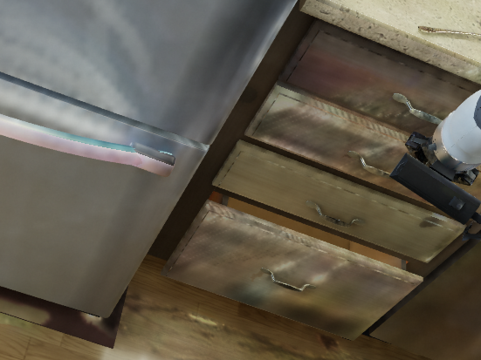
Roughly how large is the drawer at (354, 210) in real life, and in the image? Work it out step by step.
Real span ≈ 48.1 cm
Endpoints: (224, 161), (447, 245)
Span in the image = √((447 - 224)² + (245 - 161)²) = 238 px
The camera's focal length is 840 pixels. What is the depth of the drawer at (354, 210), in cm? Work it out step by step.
Depth = focal length · real span / span in the image = 840 · 48.1 / 238 = 169.8 cm
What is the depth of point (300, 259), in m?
1.733
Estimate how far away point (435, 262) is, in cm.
175.3
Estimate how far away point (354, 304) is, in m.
1.829
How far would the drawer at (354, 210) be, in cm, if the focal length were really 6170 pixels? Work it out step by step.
Depth = focal length · real span / span in the image = 6170 · 48.1 / 238 = 1247.0 cm
